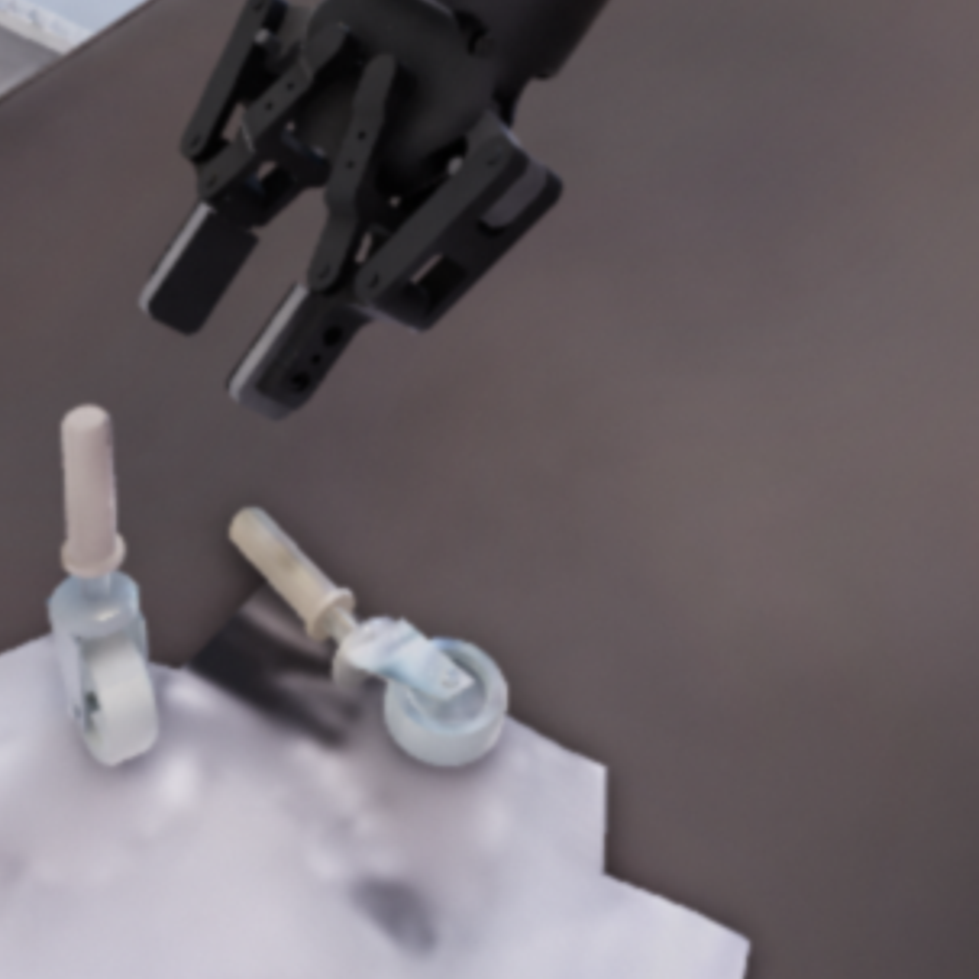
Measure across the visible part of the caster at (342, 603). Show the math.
True span: about 11.5 cm
Endpoints: (245, 510), (491, 746)
Span in pixels = sqrt((491 - 245)^2 + (746 - 510)^2) = 341 px
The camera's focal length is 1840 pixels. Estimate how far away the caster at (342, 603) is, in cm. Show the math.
Distance from the camera = focal length * true span / span in pixels = 1840 * 11.5 / 341 = 62.1 cm
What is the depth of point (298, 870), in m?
0.556
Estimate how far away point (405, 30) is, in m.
0.527
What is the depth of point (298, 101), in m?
0.539
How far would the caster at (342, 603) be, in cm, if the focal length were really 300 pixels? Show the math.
Distance from the camera = focal length * true span / span in pixels = 300 * 11.5 / 341 = 10.1 cm
